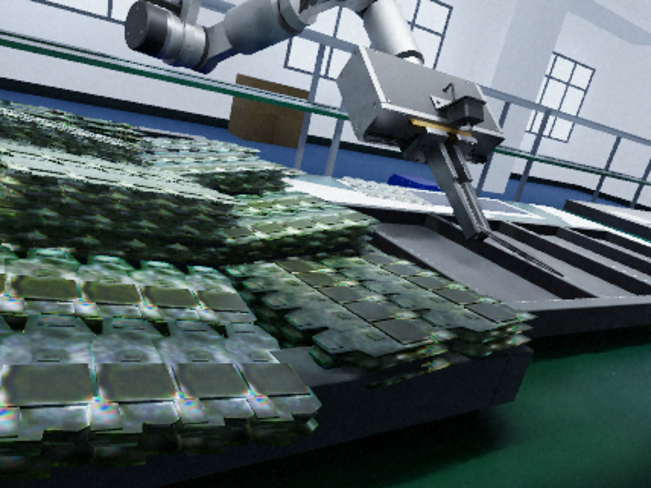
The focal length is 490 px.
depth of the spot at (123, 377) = 13.0 cm
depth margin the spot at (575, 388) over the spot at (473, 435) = 6.5 cm
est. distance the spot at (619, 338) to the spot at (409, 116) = 24.8 cm
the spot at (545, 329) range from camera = 30.9 cm
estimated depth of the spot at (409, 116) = 42.6 cm
